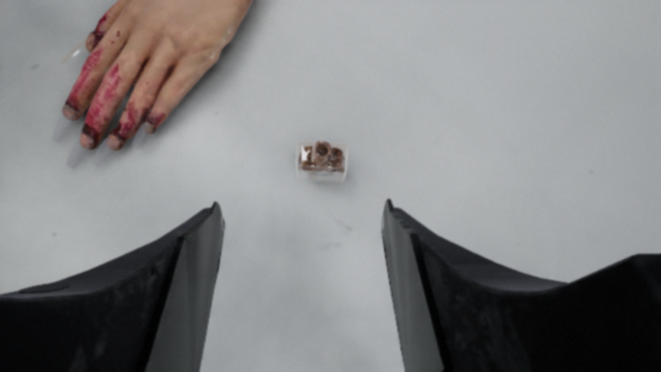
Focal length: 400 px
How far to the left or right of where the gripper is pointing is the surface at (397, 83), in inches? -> 2.6 inches right
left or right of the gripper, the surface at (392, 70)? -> right
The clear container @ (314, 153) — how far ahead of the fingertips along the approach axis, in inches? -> 3.5 inches
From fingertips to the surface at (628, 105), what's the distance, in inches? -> 12.0 inches
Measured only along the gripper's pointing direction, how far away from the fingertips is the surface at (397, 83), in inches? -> 6.7 inches
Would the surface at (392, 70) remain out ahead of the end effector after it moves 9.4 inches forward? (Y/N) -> N
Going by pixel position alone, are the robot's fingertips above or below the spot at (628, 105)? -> below
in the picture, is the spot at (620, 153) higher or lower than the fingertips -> higher
